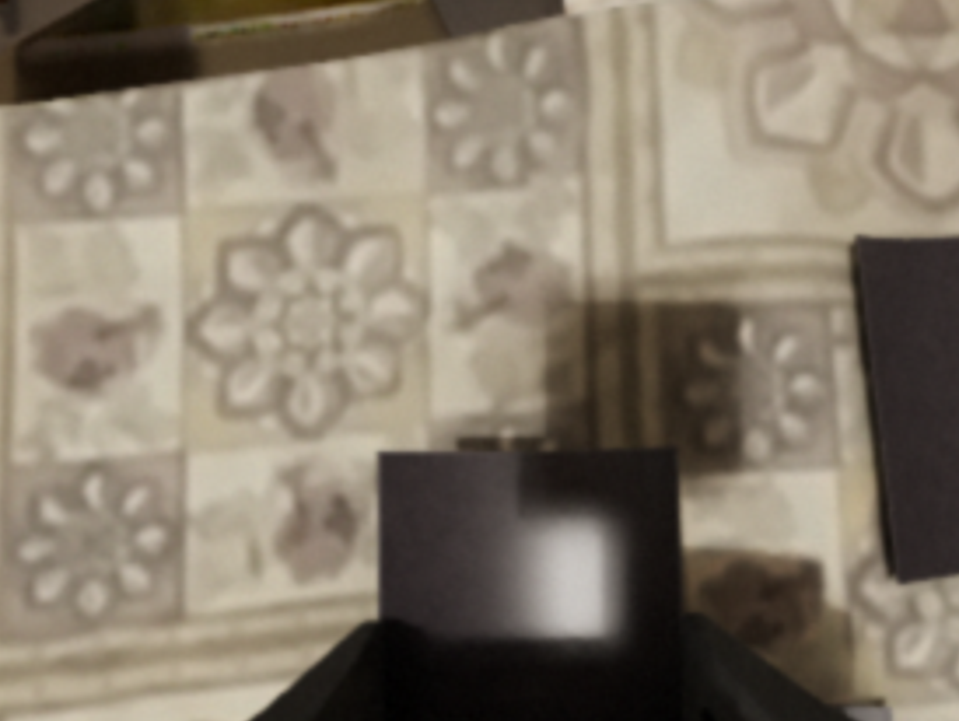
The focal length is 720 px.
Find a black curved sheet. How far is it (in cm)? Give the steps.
Pixel: (568, 694)
Edge pixels: (385, 713), (682, 706)
Size in pixels = √((682 - 385)² + (713 - 706)²) = 297 px
Physical size ≈ 4.7 cm
Distance = focal length × physical size / size in pixels = 720 × 4.7 / 297 = 11.4 cm
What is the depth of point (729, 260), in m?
0.175
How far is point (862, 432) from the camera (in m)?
0.173
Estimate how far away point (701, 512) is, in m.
0.172
